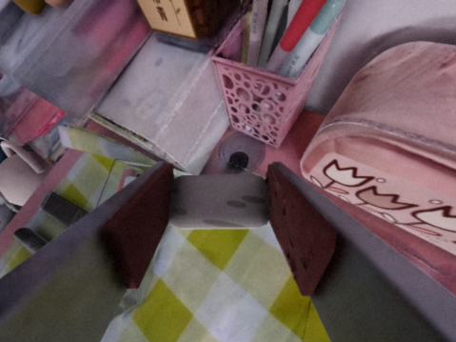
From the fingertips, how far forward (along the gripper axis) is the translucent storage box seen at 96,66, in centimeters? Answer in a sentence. The axial distance from the jaws to the translucent storage box seen at 96,66 is 8.5 cm.
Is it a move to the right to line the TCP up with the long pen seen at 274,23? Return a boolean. true
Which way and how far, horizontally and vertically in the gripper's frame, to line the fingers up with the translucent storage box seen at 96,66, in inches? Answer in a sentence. The gripper should go 4.0 in to the left and 2.5 in up.
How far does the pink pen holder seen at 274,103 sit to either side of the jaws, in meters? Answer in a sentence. The arm's lateral step to align the jaws with the pink pen holder seen at 274,103 is 0.044 m to the right.
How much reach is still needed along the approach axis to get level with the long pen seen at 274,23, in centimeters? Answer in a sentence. To be level with the long pen seen at 274,23, the gripper must still advance 8.8 cm.
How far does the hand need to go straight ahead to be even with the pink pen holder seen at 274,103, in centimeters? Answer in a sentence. The forward offset of the pink pen holder seen at 274,103 from the gripper's fingertips along the tool axis is 7.8 cm.
